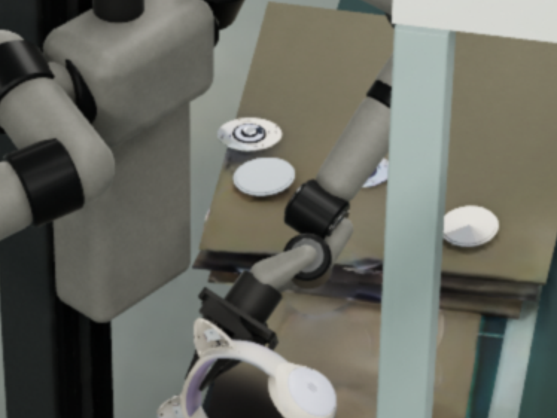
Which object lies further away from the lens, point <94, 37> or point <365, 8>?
Point <365, 8>.
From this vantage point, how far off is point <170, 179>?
3.35 meters.
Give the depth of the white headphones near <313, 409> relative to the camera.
3.15 meters.
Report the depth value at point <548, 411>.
3.42 meters.
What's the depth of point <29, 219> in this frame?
3.05 meters.
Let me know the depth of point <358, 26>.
4.02 meters.
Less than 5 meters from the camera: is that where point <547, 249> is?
Yes.
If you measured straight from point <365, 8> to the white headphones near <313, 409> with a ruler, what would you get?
1.12 meters.
